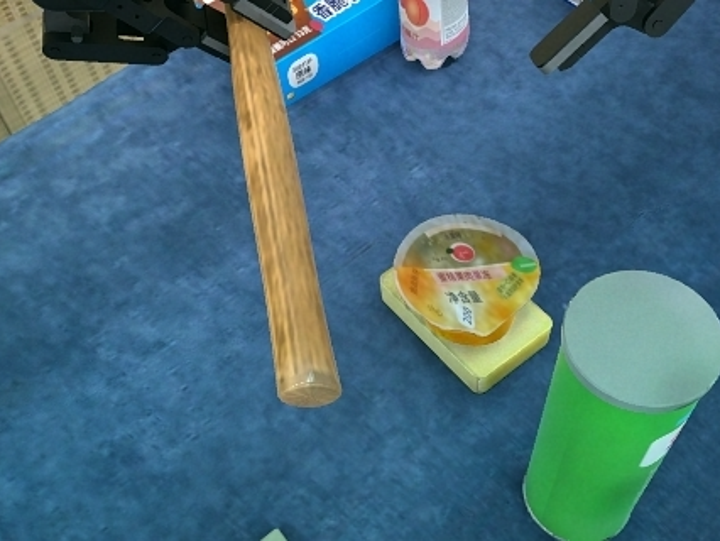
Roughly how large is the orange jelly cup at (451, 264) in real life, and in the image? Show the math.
True size ≈ 9.7 cm
Endpoints: (407, 235), (518, 310)
Size in the image = √((518 - 407)² + (310 - 235)²) = 134 px
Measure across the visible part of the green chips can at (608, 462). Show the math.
True size ≈ 6.2 cm
Endpoints: (537, 435), (650, 478)
Size in the image = √((650 - 537)² + (478 - 435)²) = 121 px
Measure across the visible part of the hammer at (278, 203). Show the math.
True size ≈ 2.4 cm
Endpoints: (250, 208), (303, 200)
Size in the image = √((303 - 250)² + (208 - 200)²) = 54 px
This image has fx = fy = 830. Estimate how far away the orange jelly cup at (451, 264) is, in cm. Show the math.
Distance = focal length × true size / size in the image = 830 × 9.7 / 134 = 60.1 cm
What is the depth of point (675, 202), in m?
0.669
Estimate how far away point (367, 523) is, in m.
0.544
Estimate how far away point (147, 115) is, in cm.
77.8
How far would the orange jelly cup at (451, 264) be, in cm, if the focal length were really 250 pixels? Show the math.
Distance = focal length × true size / size in the image = 250 × 9.7 / 134 = 18.1 cm
